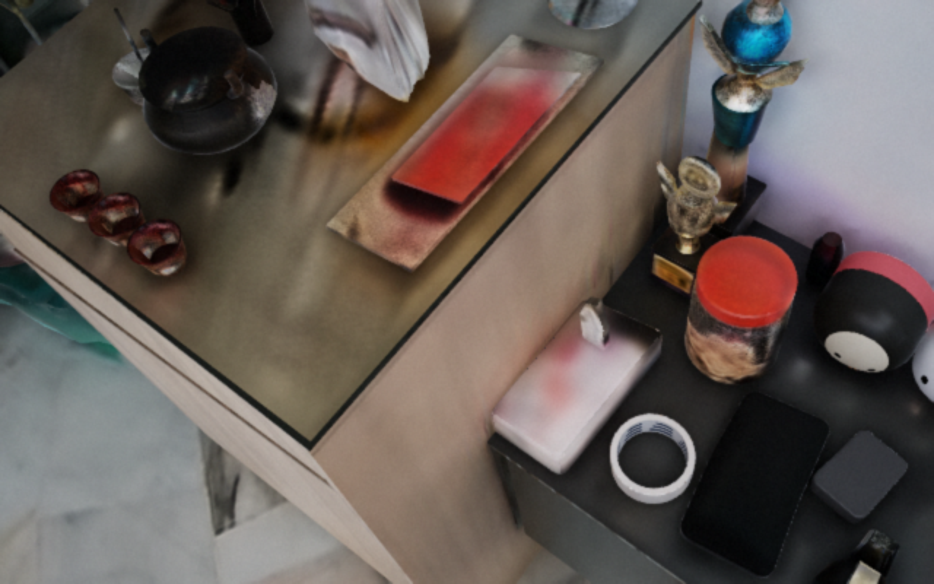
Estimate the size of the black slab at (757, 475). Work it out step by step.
True size: about 19.3 cm
Edge pixels: (721, 559), (790, 404)
Size in pixels = sqrt((790 - 721)^2 + (559 - 404)^2) = 170 px
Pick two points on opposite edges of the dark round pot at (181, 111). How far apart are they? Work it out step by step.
True size: about 12.9 cm
Edge pixels: (176, 151), (200, 26)
Size in pixels = sqrt((200 - 176)^2 + (151 - 26)^2) = 127 px
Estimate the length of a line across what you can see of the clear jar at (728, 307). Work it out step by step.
True size: about 10.2 cm
Edge pixels: (691, 298), (787, 322)
Size in pixels = sqrt((787 - 691)^2 + (322 - 298)^2) = 99 px
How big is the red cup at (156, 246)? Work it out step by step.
True size: about 5.1 cm
Edge pixels: (127, 246), (185, 246)
Size in pixels = 185 - 127 = 58 px
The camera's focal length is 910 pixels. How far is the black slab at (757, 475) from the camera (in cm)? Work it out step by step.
Depth = focal length * true size / size in pixels = 910 * 19.3 / 170 = 103.3 cm
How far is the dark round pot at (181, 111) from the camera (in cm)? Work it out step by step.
Depth = focal length * true size / size in pixels = 910 * 12.9 / 127 = 92.4 cm
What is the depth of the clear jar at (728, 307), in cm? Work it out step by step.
Depth = focal length * true size / size in pixels = 910 * 10.2 / 99 = 93.8 cm
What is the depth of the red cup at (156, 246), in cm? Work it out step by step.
Depth = focal length * true size / size in pixels = 910 * 5.1 / 58 = 80.0 cm
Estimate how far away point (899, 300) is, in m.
0.973
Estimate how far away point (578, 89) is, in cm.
87.2
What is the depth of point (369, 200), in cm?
84.0
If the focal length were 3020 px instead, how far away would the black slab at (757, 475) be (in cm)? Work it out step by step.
Depth = focal length * true size / size in pixels = 3020 * 19.3 / 170 = 342.9 cm
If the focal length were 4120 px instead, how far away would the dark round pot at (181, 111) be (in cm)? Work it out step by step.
Depth = focal length * true size / size in pixels = 4120 * 12.9 / 127 = 418.5 cm
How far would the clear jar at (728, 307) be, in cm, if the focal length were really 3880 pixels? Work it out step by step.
Depth = focal length * true size / size in pixels = 3880 * 10.2 / 99 = 399.8 cm
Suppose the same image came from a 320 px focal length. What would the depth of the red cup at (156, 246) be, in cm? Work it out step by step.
Depth = focal length * true size / size in pixels = 320 * 5.1 / 58 = 28.1 cm
